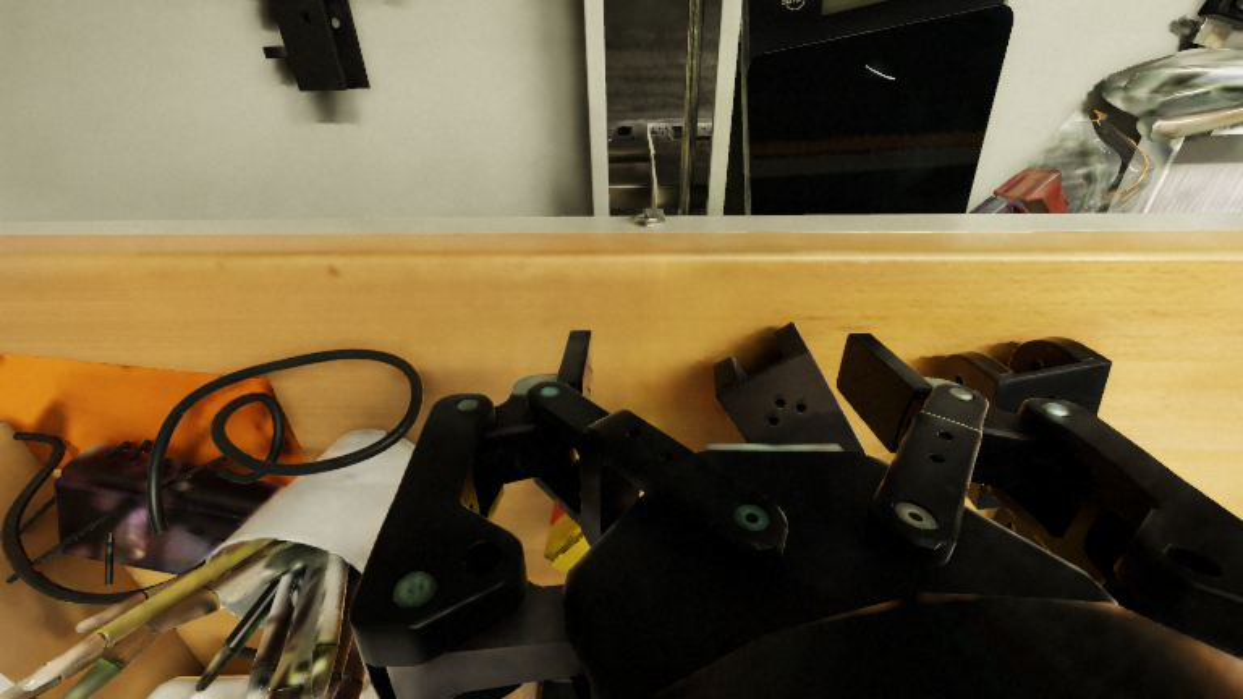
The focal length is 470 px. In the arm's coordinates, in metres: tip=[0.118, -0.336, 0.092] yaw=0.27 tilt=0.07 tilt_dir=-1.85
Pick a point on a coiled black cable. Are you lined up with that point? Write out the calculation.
Coiled black cable: pixel (339, 355)
Where the gripper would land: (692, 275)
Offset right in the picture ≈ -0.183 m
Offset up in the picture ≈ -0.045 m
Picture right, in the arm's axes = (cos(yaw), sin(yaw)) = (cos(0.27), sin(0.27)) = (0.964, 0.267)
Picture up, in the arm's axes = (-sin(yaw), cos(yaw)) = (-0.267, 0.964)
Move = offset right × picture right + offset up × picture up = -0.183 × (0.964, 0.267) + (-0.045) × (-0.267, 0.964) = (-0.164, -0.092) m
Goal = tip + move = (0.118, -0.336) + (-0.164, -0.092) = (-0.046, -0.428) m
Length of the move = √((-0.164)² + (-0.092)²) = 0.188 m
Lined up (within 0.02 m)? 0.188 ≥ 0.02, so no
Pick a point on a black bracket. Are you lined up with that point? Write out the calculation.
Black bracket: pixel (309, 33)
Where the gripper would land: (692, 275)
Offset right in the picture ≈ -0.226 m
Offset up in the picture ≈ 0.104 m
Picture right, in the arm's axes = (cos(yaw), sin(yaw)) = (cos(0.27), sin(0.27)) = (0.964, 0.267)
Picture up, in the arm's axes = (-sin(yaw), cos(yaw)) = (-0.267, 0.964)
Move = offset right × picture right + offset up × picture up = -0.226 × (0.964, 0.267) + 0.104 × (-0.267, 0.964) = (-0.246, 0.040) m
Goal = tip + move = (0.118, -0.336) + (-0.246, 0.040) = (-0.128, -0.296) m
Length of the move = √((-0.246)² + 0.040²) = 0.249 m
Lined up (within 0.02 m)? 0.249 ≥ 0.02, so no
